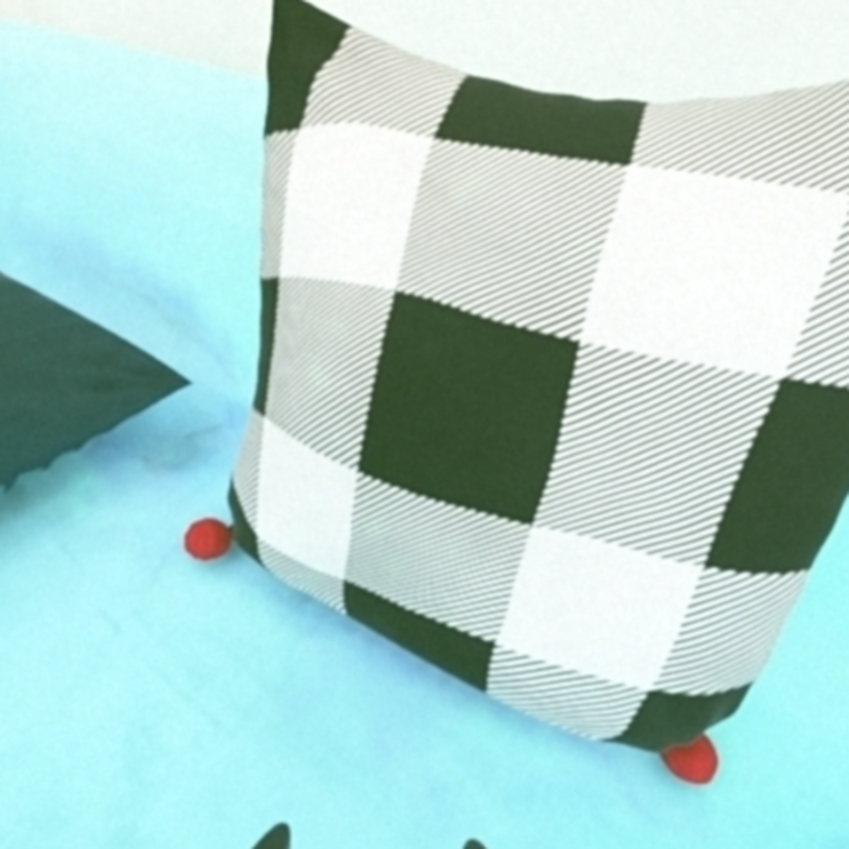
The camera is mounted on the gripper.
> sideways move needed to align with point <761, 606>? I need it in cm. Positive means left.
-16.5
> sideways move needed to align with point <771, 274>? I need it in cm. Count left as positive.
-14.5
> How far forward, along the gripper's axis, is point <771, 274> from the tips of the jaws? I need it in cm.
4.5
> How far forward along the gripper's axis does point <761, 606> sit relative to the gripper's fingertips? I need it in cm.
8.1
